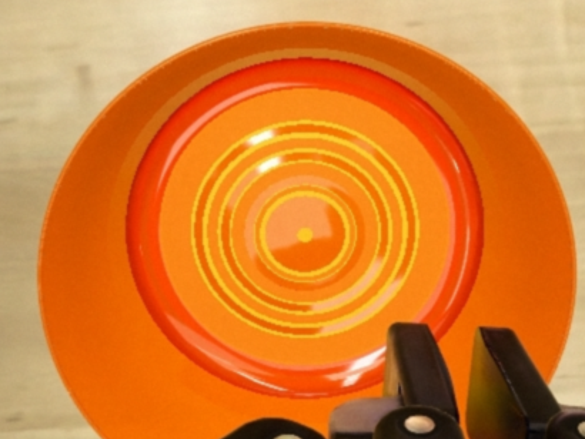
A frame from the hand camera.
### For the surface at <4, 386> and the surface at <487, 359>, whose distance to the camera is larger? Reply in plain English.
From the camera's viewpoint, the farther of the surface at <4, 386> and the surface at <487, 359> is the surface at <4, 386>.

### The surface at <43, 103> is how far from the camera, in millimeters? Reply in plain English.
From the look of it, the surface at <43, 103> is 230 millimetres from the camera.

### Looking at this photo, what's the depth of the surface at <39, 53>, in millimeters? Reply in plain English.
The distance between the lens and the surface at <39, 53> is 227 millimetres.

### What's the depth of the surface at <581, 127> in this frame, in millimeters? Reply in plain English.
The distance between the lens and the surface at <581, 127> is 232 millimetres.

